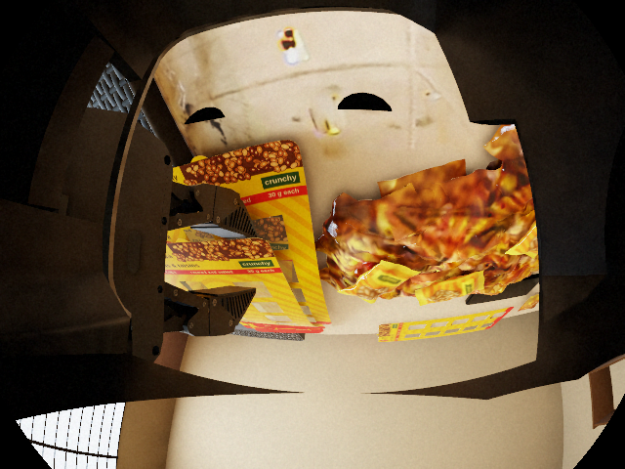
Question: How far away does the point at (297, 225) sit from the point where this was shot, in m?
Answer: 0.228 metres

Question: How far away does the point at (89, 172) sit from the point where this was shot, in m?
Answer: 0.042 metres

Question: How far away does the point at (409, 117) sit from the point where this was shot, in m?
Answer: 0.154 metres

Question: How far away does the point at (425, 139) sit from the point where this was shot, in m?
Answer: 0.166 metres

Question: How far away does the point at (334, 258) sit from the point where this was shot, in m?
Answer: 0.261 metres

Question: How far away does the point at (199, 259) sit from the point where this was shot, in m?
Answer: 0.213 metres

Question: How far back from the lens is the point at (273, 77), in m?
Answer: 0.141 metres

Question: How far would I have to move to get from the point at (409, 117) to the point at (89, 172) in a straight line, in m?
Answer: 0.185 metres

